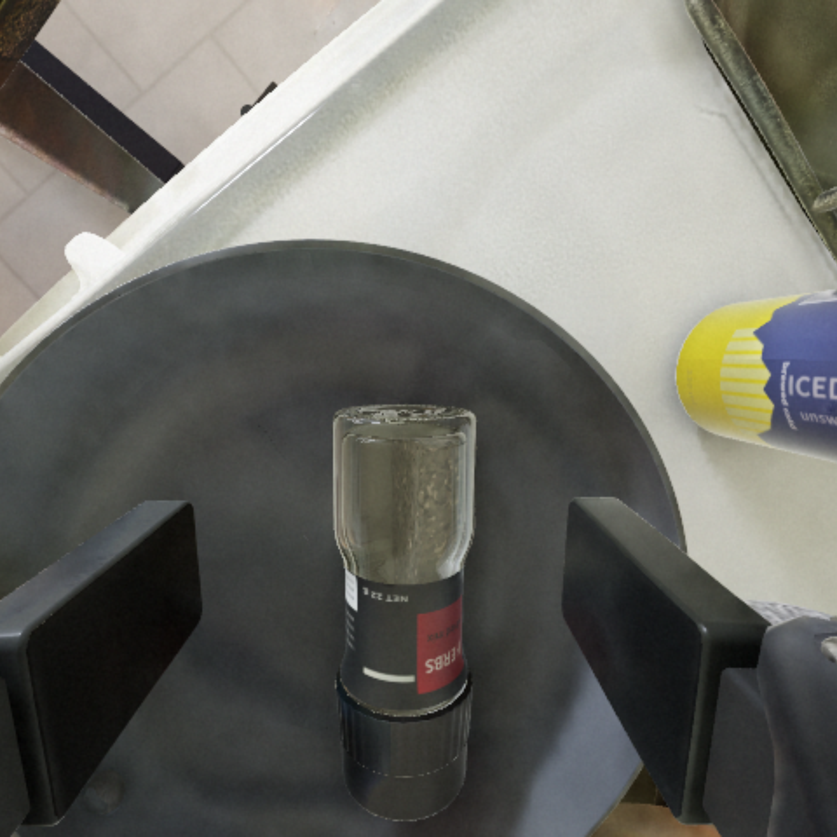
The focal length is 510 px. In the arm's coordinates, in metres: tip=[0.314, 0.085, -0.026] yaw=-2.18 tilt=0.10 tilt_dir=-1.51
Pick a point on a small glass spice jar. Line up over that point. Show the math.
Small glass spice jar: at (403, 625)
Spot straight below the gripper: (377, 478)
Error right in the image: about 0.007 m
Error up in the image: about -0.043 m
Image right, in the arm's axes = (cos(yaw), sin(yaw)) = (cos(-2.18), sin(-2.18)) = (-0.572, -0.820)
Image up, in the arm's axes = (-sin(yaw), cos(yaw)) = (0.820, -0.572)
Move = error right * image right + error up * image up = 0.007 * (-0.572, -0.820) + (-0.043) * (0.820, -0.572) = (-0.039, 0.019) m
Target = tip + move = (0.314, 0.085) + (-0.039, 0.019) = (0.275, 0.104) m
Length of the move = sqrt((-0.039)^2 + 0.019^2) = 0.043 m
Already lined up (within 0.02 m)? 0.043 >= 0.02, so no
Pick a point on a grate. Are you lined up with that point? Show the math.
Grate: at (811, 203)
Spot straight below the gripper: (377, 478)
Error right in the image: about 0.183 m
Error up in the image: about 0.095 m
Image right, in the arm's axes = (cos(yaw), sin(yaw)) = (cos(-2.18), sin(-2.18)) = (-0.572, -0.820)
Image up, in the arm's axes = (-sin(yaw), cos(yaw)) = (0.820, -0.572)
Move = error right * image right + error up * image up = 0.183 * (-0.572, -0.820) + 0.095 * (0.820, -0.572) = (-0.027, -0.204) m
Target = tip + move = (0.314, 0.085) + (-0.027, -0.204) = (0.287, -0.119) m
Length of the move = sqrt((-0.027)^2 + (-0.204)^2) = 0.206 m
Lined up (within 0.02 m)? 0.206 >= 0.02, so no
